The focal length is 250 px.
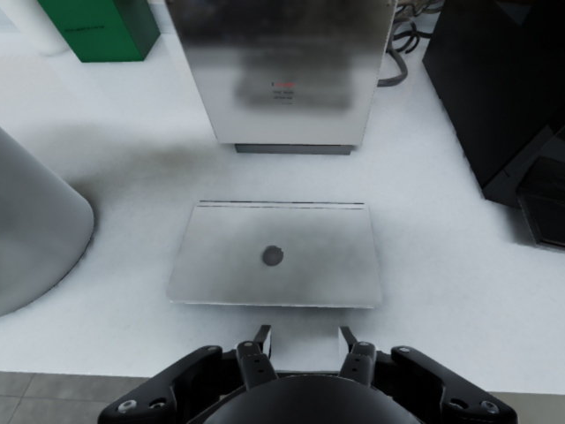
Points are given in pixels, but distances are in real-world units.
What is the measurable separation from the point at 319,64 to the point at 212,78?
0.10 metres

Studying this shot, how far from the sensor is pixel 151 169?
32.4 cm

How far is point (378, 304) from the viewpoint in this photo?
18.8 cm

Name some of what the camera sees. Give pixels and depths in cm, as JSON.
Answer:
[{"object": "light grey slab", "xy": [264, 205], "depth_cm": 24.9}, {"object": "grey rectangular slab", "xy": [214, 246], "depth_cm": 22.8}]

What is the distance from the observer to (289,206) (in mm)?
245

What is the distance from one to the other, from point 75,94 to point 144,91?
4.32 inches

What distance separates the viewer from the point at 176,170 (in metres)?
0.32

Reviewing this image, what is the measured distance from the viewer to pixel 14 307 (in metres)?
0.23

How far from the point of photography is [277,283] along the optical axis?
20.4 centimetres

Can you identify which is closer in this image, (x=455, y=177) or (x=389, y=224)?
(x=389, y=224)

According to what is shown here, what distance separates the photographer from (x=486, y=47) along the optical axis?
25.7 centimetres

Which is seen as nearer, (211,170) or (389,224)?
(389,224)

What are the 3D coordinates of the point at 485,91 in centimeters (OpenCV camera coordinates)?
(22.9, -13.5, 25.7)

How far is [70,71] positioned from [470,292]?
686 millimetres

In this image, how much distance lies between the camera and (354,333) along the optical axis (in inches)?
7.93

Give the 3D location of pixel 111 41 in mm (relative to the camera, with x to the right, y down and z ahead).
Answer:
(-291, -293, 451)

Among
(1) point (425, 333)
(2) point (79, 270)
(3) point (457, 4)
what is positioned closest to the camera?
(1) point (425, 333)

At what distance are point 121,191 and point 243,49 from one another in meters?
0.21
